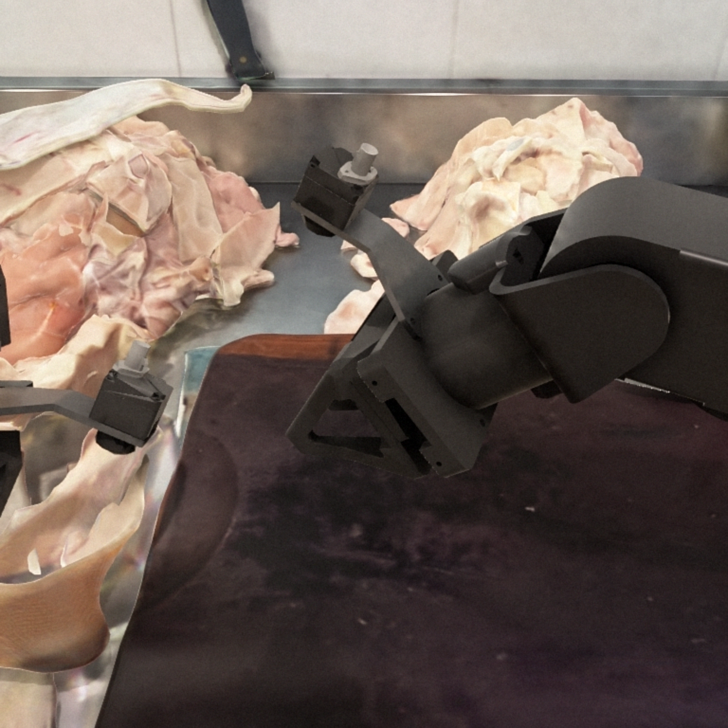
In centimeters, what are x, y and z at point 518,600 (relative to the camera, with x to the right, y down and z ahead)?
(8.1, 12.4, 39.5)

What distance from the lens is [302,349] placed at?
1.865 feet

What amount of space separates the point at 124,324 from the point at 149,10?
1.331ft

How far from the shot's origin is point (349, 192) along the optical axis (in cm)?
30.2

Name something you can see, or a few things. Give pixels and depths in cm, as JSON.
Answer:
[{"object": "pale pork skin strip", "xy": [63, 121], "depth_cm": 64.2}, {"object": "small pork fat scrap", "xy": [511, 149], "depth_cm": 63.1}]

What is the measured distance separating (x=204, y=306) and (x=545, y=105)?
44.3 cm

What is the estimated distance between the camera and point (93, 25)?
0.802m

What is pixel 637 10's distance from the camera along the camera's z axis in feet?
2.626

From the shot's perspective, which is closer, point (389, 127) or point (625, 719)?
point (625, 719)

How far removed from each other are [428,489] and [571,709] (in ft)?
0.486

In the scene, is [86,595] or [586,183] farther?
[586,183]

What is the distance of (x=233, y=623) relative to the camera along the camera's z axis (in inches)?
14.96

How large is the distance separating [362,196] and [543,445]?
0.241 metres

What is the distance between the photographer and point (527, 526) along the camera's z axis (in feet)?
1.424

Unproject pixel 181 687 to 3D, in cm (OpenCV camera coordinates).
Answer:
(-8.6, 15.3, 35.4)

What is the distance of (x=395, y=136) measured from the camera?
84.7 centimetres

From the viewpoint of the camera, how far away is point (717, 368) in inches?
10.58

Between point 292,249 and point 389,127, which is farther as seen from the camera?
point 389,127
